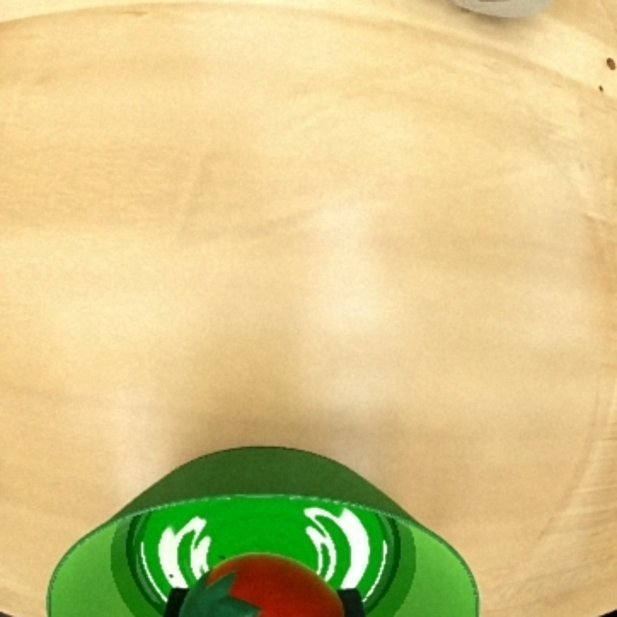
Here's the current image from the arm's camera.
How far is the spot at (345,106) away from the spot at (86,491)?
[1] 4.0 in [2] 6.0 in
[2]
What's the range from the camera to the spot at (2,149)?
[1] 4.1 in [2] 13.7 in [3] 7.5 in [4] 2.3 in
[1]
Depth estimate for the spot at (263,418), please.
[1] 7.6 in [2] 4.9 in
[2]
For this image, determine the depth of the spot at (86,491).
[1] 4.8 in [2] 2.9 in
[1]
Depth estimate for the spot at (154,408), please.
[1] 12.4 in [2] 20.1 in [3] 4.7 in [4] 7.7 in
[3]
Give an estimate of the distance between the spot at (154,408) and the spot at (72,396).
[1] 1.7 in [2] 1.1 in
[2]
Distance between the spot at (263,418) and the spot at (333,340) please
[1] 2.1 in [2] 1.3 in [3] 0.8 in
[2]
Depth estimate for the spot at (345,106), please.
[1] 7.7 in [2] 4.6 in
[2]
